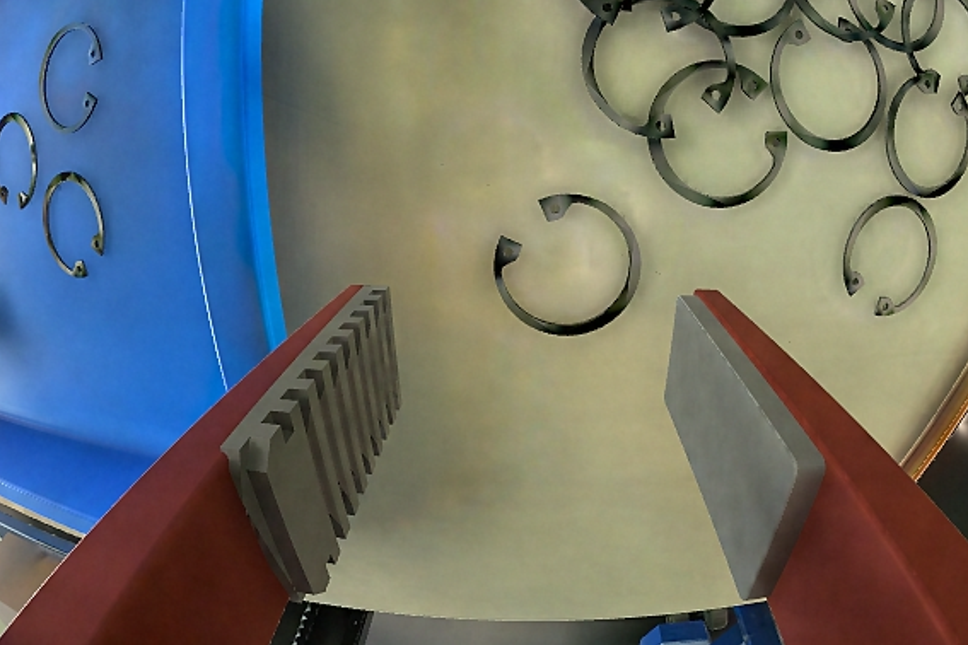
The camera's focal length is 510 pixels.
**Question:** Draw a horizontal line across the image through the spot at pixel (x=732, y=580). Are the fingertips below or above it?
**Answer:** Above

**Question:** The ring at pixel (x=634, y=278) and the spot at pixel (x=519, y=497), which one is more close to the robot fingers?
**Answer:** The ring at pixel (x=634, y=278)

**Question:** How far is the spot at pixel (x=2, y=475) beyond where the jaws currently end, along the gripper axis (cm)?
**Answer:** 1.7 centimetres

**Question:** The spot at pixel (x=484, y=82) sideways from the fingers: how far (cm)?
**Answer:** Left by 1.1 centimetres

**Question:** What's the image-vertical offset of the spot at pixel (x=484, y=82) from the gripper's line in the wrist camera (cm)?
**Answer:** Up by 4.2 centimetres

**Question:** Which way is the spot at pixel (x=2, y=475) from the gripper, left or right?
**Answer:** Left

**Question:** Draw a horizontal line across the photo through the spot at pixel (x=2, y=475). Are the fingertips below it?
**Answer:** No

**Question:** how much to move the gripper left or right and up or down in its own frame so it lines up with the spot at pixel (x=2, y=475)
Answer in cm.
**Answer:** Left by 22.7 centimetres, then down by 7.7 centimetres

